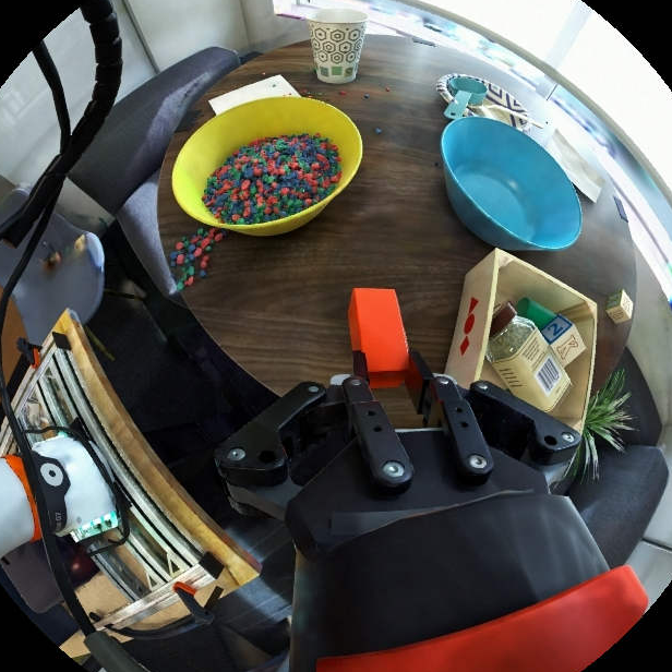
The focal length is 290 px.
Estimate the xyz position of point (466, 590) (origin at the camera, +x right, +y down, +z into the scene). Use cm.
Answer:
(1.8, 3.5, 2.6)

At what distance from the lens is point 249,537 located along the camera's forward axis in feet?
3.720

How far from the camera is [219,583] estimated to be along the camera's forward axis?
321 millimetres

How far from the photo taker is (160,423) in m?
1.221

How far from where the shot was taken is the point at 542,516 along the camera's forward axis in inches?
1.30

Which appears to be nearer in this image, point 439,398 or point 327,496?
point 327,496

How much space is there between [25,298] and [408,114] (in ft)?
5.755

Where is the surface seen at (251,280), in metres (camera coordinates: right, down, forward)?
(-0.080, -0.052, 0.259)

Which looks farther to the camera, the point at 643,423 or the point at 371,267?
the point at 643,423

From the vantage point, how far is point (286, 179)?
0.222m

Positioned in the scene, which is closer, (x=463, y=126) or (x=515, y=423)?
(x=515, y=423)

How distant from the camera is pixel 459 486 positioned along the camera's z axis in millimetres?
70

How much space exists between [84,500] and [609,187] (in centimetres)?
100.2

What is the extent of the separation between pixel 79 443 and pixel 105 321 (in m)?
1.415

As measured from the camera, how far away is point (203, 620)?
0.756 feet

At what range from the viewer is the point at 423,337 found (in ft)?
0.830

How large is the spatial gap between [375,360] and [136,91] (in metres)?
1.503
